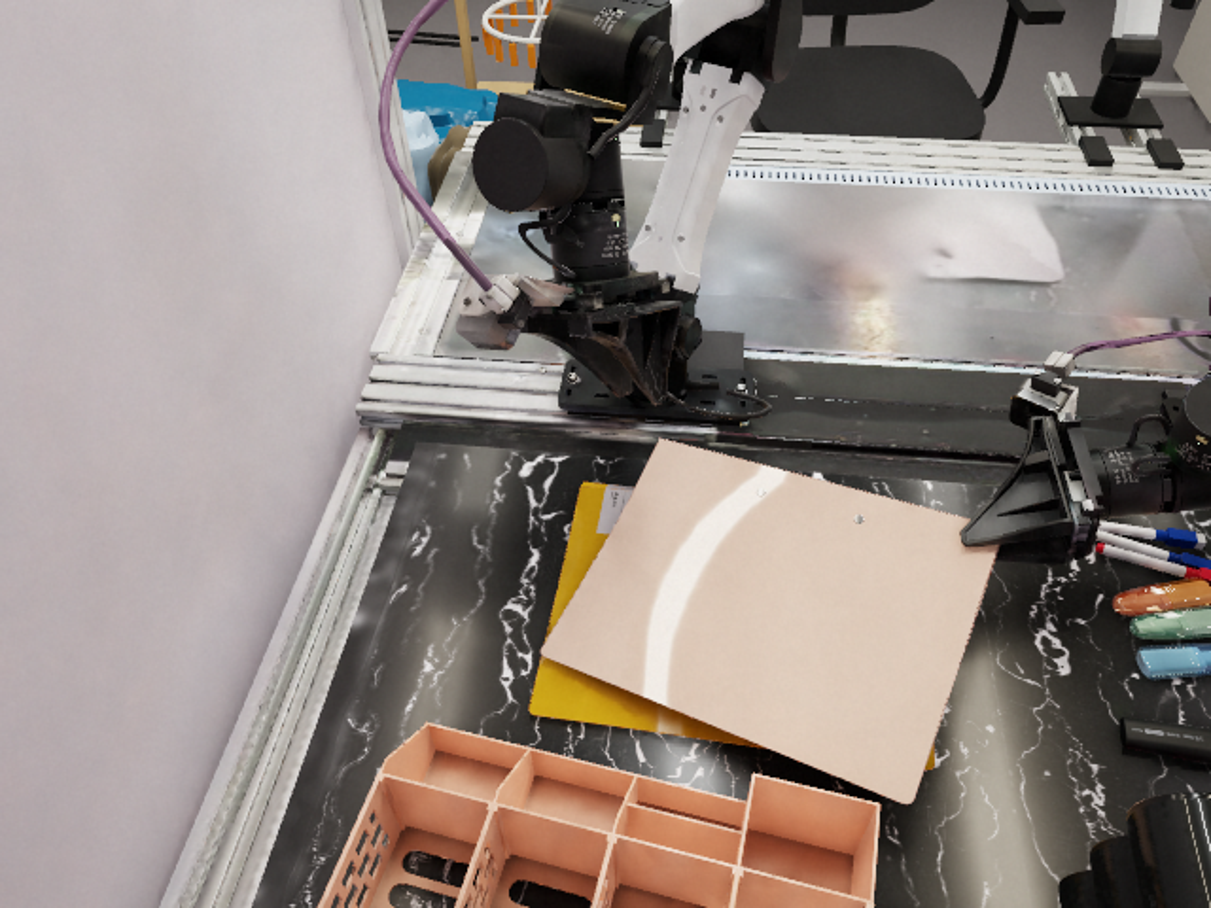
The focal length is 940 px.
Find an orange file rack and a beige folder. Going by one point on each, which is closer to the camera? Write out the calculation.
Orange file rack: pixel (799, 854), depth ~ 66.7 cm
Beige folder: pixel (757, 579), depth ~ 77.6 cm
Comparison: 66.7 < 77.6
Answer: orange file rack
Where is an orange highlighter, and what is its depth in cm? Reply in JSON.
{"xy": [1189, 596], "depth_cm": 79.3}
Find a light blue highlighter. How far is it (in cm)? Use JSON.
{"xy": [1172, 655], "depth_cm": 75.6}
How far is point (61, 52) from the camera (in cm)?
55.3
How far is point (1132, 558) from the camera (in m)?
0.828
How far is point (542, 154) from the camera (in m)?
0.575
